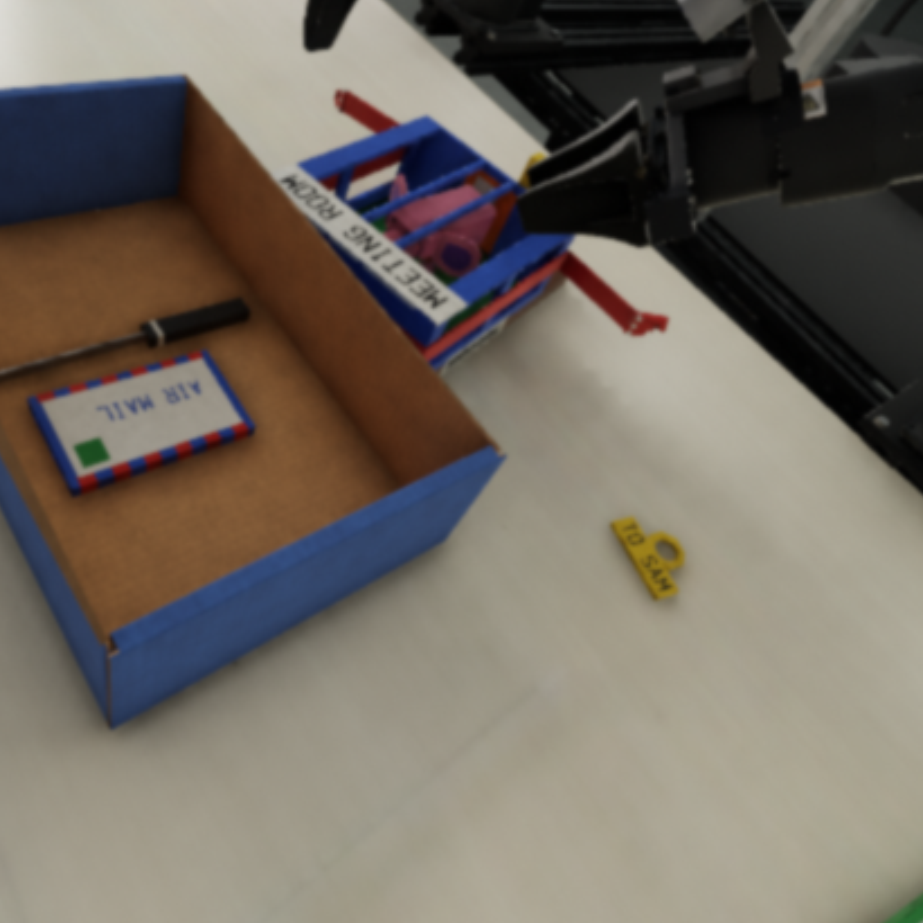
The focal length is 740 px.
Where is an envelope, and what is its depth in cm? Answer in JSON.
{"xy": [91, 417], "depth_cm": 36.7}
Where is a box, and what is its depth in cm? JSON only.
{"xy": [350, 415], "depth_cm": 42.1}
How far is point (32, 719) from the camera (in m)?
0.291
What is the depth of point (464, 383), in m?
0.472
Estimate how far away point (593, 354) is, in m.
0.526
